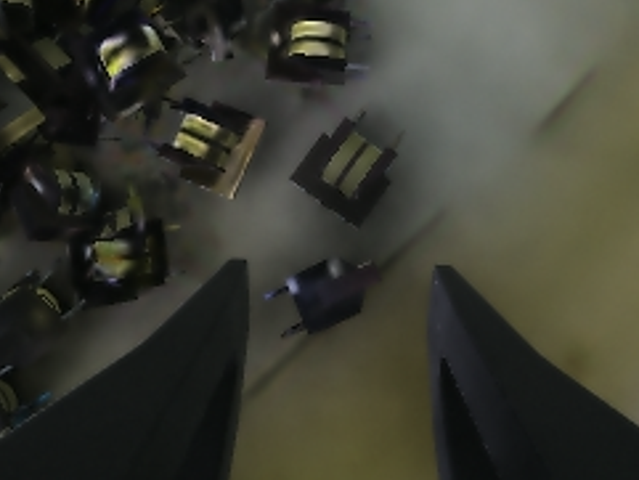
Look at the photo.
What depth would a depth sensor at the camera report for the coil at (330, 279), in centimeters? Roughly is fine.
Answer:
12 centimeters
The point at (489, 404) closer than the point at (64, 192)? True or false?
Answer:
true
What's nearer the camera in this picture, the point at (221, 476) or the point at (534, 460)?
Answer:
the point at (534, 460)
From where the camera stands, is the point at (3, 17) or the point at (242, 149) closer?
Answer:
the point at (3, 17)
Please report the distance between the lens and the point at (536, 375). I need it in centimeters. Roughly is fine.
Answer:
8 centimeters
